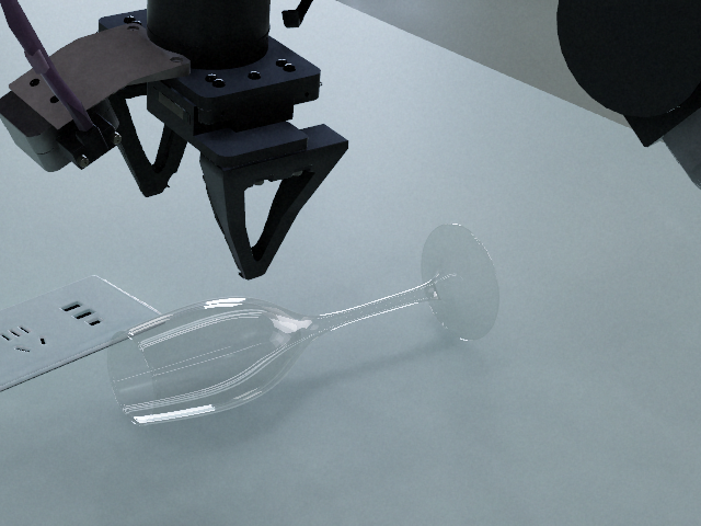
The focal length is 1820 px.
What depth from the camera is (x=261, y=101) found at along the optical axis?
2.689 ft

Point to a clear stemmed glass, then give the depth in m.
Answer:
(254, 334), 0.920 m

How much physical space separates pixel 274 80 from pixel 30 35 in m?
0.119

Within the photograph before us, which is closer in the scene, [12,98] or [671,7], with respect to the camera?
[671,7]

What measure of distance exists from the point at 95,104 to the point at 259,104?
0.073m

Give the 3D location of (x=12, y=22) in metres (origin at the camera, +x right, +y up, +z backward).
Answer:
(-0.140, 0.099, -0.752)

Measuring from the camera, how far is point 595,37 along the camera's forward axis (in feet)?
2.144

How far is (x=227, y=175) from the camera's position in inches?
31.56

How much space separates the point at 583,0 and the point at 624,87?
0.034 m

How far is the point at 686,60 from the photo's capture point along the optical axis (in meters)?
0.632

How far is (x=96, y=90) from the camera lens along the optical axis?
810 mm

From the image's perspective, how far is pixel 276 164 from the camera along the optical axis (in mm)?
816

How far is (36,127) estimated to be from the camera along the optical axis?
810 mm

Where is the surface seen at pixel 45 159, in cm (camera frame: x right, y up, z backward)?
(-13.7, 4.6, -81.6)

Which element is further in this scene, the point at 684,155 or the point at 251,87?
the point at 251,87

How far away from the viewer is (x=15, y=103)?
82.8 cm

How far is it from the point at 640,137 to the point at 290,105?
212 mm
